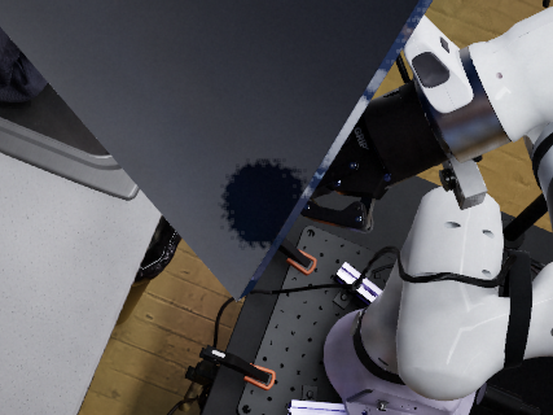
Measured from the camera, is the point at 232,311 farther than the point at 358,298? Yes
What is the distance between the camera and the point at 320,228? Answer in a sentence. That's 184 cm.
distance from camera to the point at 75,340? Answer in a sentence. That's 167 cm.
